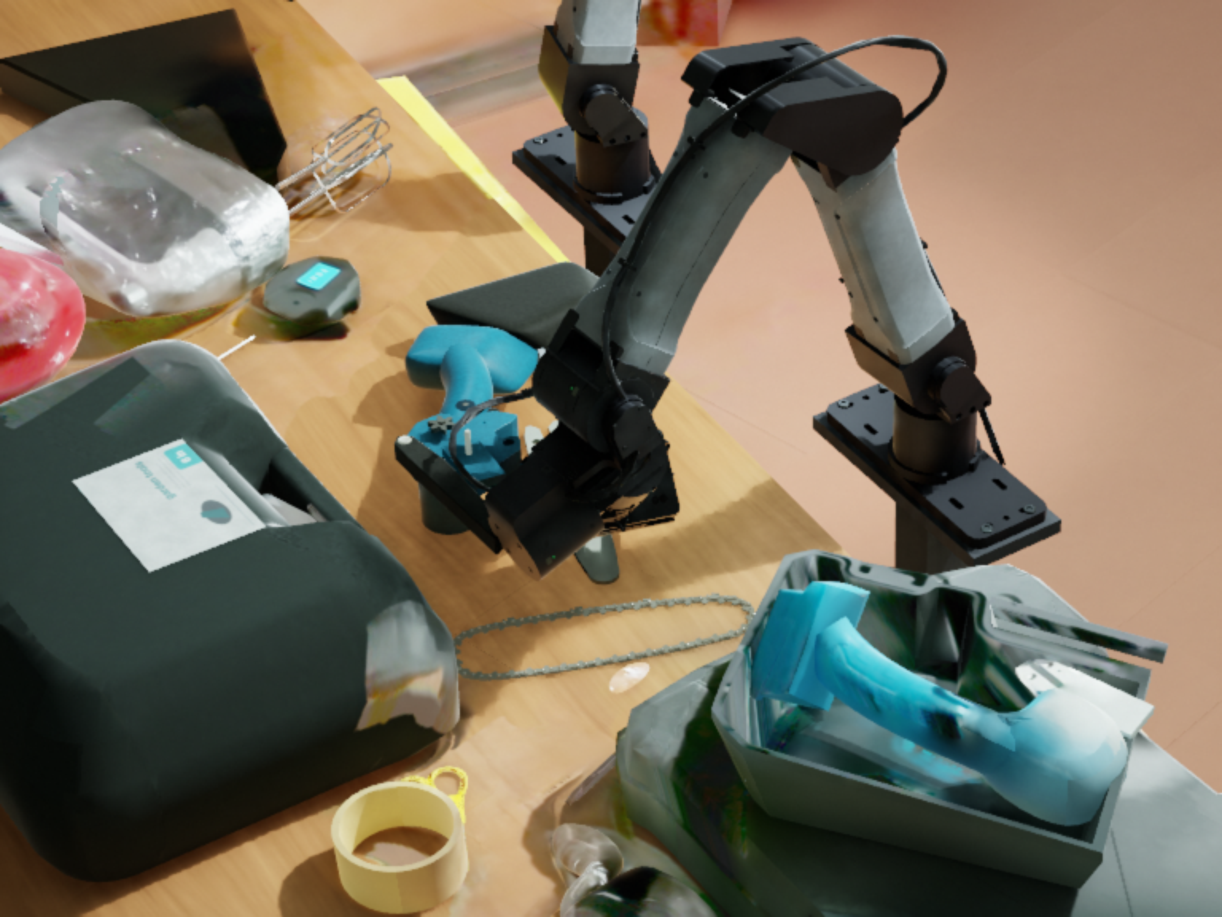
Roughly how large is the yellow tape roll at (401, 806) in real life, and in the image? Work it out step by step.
Real size ≈ 8.5 cm
Edge pixels: (335, 858), (464, 836)
Apparent size = √((464 - 335)² + (858 - 836)²) = 131 px
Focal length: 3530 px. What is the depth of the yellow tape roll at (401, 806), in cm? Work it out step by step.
Distance from the camera = focal length · real size / apparent size = 3530 · 8.5 / 131 = 229.0 cm
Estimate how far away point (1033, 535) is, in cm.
261.4
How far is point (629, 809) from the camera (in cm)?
238.0
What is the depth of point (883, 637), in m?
2.38
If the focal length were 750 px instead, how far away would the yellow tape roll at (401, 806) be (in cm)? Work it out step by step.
Distance from the camera = focal length · real size / apparent size = 750 · 8.5 / 131 = 48.7 cm
